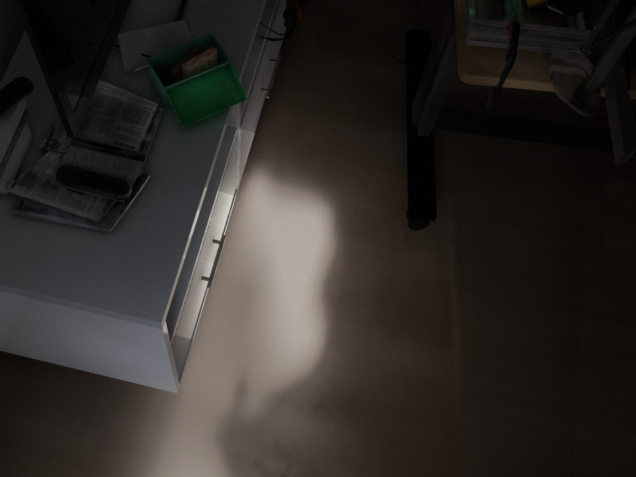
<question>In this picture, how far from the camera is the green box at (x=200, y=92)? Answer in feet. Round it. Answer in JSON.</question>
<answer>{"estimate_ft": 5}</answer>
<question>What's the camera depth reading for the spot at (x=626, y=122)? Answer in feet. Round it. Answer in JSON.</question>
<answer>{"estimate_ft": 5}</answer>
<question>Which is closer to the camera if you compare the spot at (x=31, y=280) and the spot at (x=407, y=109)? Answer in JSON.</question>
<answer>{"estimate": "spot at (x=31, y=280)"}</answer>
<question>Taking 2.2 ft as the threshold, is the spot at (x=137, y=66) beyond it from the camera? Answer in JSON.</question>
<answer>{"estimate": true}</answer>
